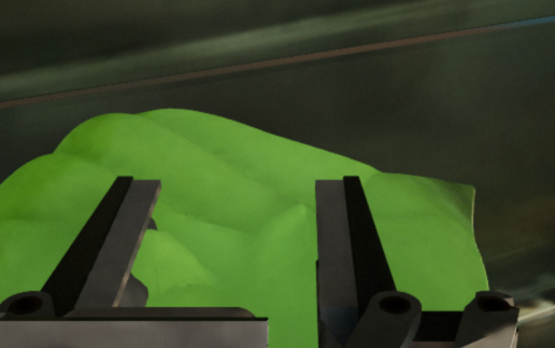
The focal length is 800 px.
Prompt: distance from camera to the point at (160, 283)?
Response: 7.8 inches

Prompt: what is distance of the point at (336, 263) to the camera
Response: 6.9 inches

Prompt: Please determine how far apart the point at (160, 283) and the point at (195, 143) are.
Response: 2.5 inches

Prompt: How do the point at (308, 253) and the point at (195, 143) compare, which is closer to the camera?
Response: the point at (308, 253)

